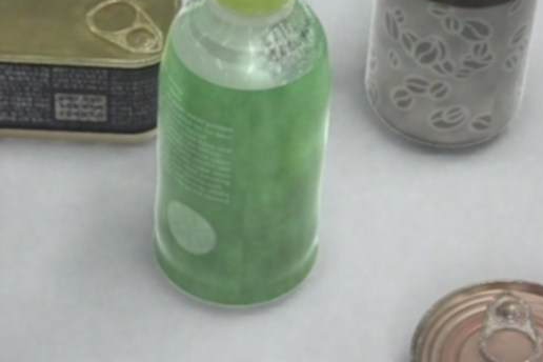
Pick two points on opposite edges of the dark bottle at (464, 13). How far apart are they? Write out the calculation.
Real span ≈ 6.5 cm
Edges: (373, 2), (534, 22)
Span in pixels = √((534 - 373)² + (22 - 2)²) = 162 px
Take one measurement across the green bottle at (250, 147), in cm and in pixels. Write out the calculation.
Real span ≈ 6.2 cm
Edges: (157, 143), (324, 151)
Span in pixels = √((324 - 157)² + (151 - 143)²) = 167 px
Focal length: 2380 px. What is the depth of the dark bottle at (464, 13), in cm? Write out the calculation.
Depth = focal length × real span / span in pixels = 2380 × 6.5 / 162 = 95.5 cm
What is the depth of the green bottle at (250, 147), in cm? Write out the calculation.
Depth = focal length × real span / span in pixels = 2380 × 6.2 / 167 = 88.4 cm
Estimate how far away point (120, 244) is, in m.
0.929
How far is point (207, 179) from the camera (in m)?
0.862
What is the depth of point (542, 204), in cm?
96.5
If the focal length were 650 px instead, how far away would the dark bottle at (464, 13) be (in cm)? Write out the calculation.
Depth = focal length × real span / span in pixels = 650 × 6.5 / 162 = 26.1 cm
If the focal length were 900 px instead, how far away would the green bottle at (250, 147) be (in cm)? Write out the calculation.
Depth = focal length × real span / span in pixels = 900 × 6.2 / 167 = 33.4 cm
